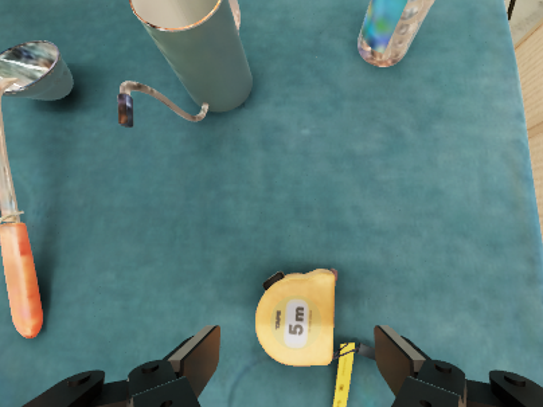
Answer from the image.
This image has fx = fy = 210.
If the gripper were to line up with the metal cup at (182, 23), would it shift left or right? left
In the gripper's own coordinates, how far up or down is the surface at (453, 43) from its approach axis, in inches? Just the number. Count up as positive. 10.6
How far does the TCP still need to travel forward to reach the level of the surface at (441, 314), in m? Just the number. 0.064
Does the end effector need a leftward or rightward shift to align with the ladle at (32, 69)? left
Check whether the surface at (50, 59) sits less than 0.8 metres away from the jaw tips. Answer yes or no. yes
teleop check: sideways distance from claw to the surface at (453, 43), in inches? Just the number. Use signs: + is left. -6.6
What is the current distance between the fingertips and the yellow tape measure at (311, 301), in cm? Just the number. 3.4
